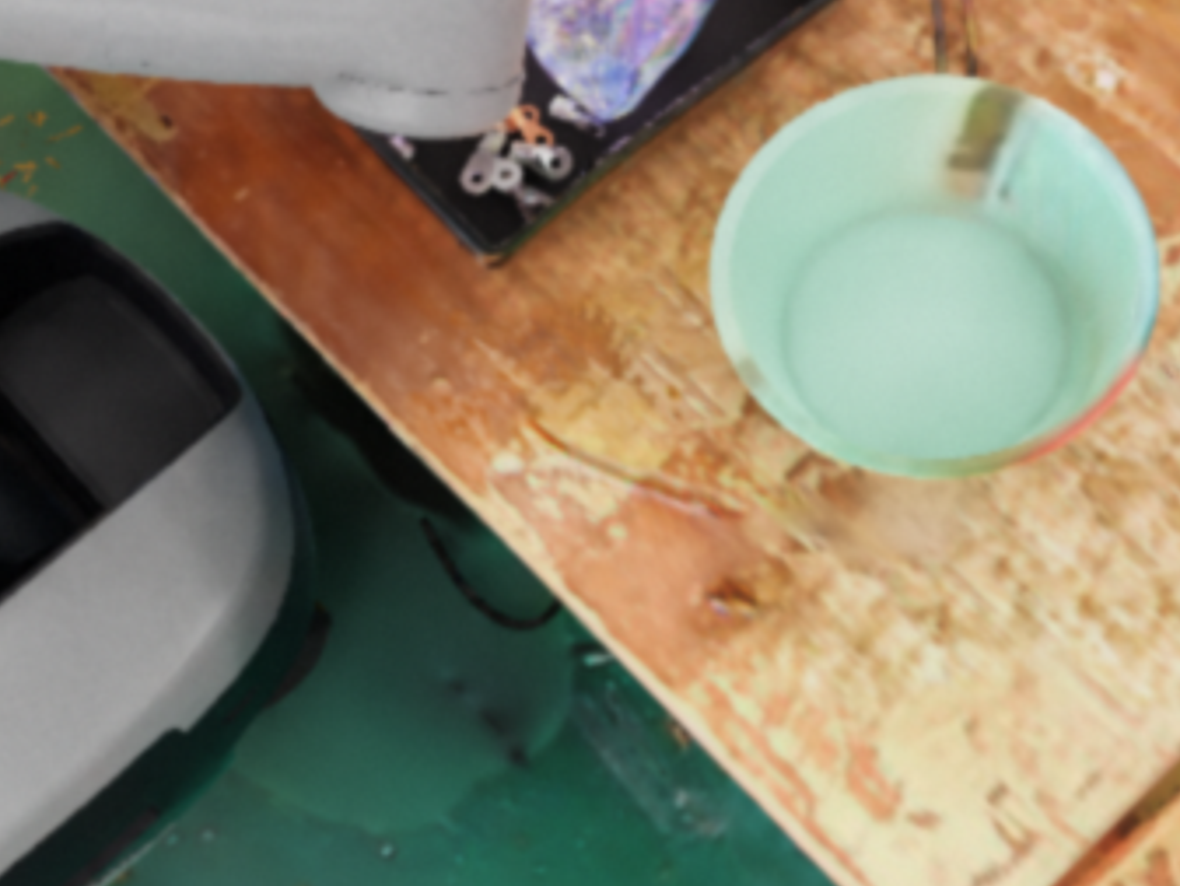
I need the width of the pale green basin. Roughly is fine.

27 centimeters

Camera distance of the pale green basin? Roughly is fine.

153 centimeters

